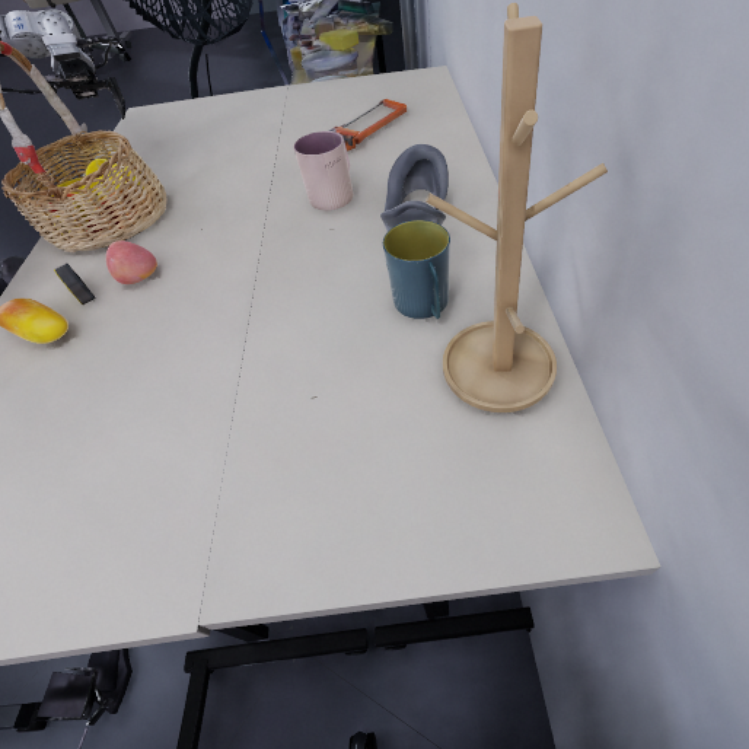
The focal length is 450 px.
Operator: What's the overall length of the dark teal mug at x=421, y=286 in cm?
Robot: 12 centimeters.
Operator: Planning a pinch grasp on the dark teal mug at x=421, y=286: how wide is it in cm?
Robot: 7 centimeters.
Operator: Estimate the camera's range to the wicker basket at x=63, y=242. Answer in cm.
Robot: 71 centimeters.
